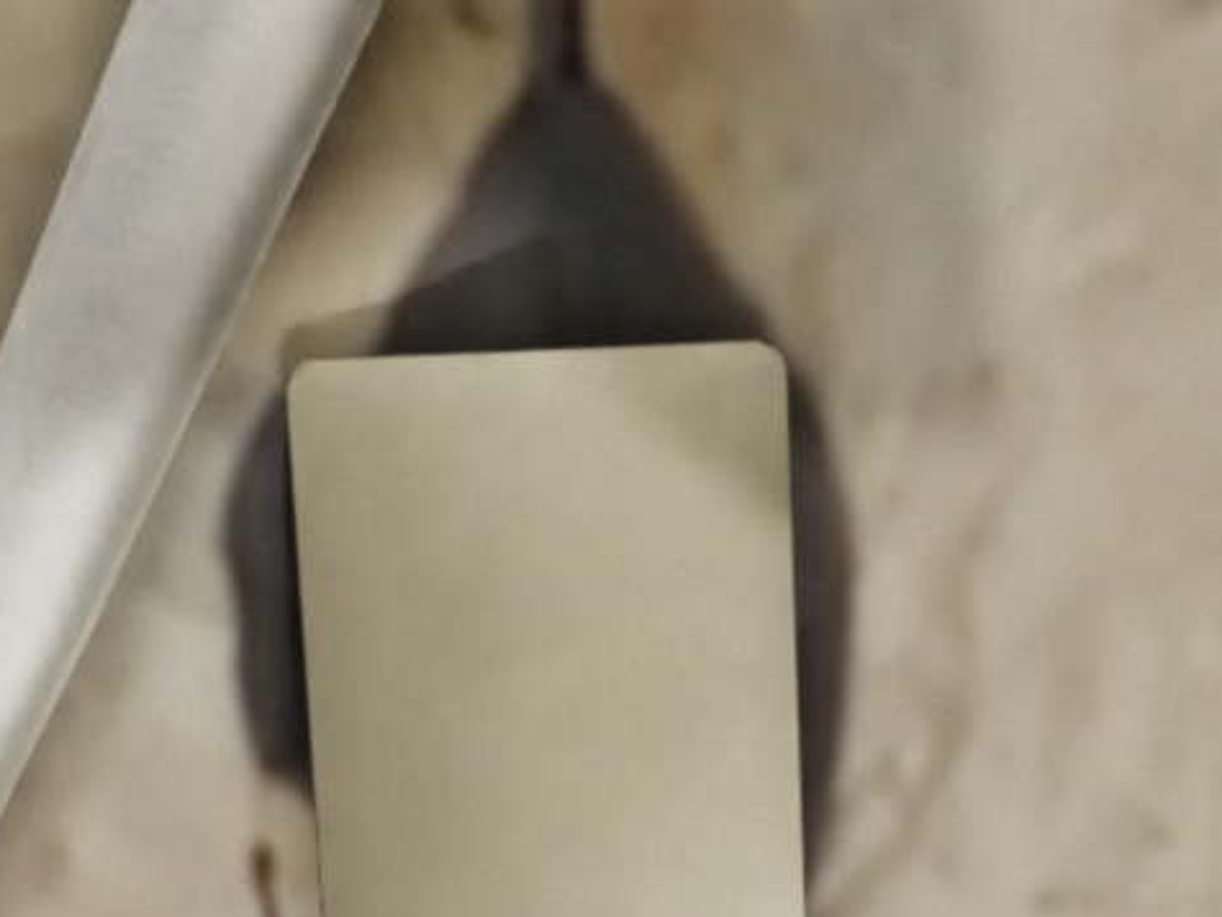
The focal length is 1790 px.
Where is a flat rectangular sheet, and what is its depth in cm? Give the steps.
Location: (463, 628)
Edges: (308, 702), (798, 682)
Apparent size = √((798 - 308)² + (702 - 682)²) = 490 px
True size ≈ 4.0 cm
Depth = focal length · true size / apparent size = 1790 · 4.0 / 490 = 14.6 cm
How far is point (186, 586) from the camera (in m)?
0.148
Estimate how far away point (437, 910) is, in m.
0.147
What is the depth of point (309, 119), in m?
0.131
